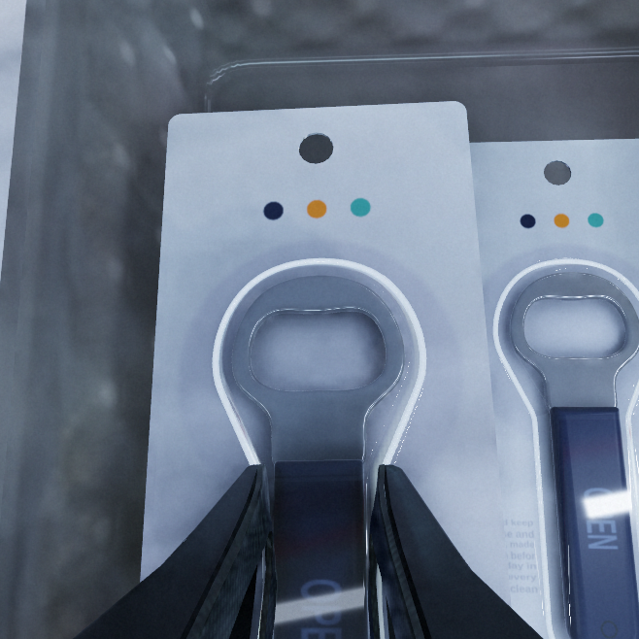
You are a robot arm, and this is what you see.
From where this photo was taken, how far away is pixel (40, 148)?
11.5 centimeters.
Camera-to-pixel (233, 224) range?
12.5 centimeters.
camera to pixel (219, 211) distance pls
12.6 centimeters.
please estimate depth for pixel (285, 127)
13.0 centimeters.
Say the depth of pixel (51, 353).
11.1 centimeters.
How far are pixel (219, 211) and pixel (358, 133) from each other?
3.8 centimeters.
Tell me the distance from the camera to pixel (358, 133).
12.9 centimeters.
Tell me how far into the scene pixel (121, 346) sits, measured from the camera.
13.1 centimeters.
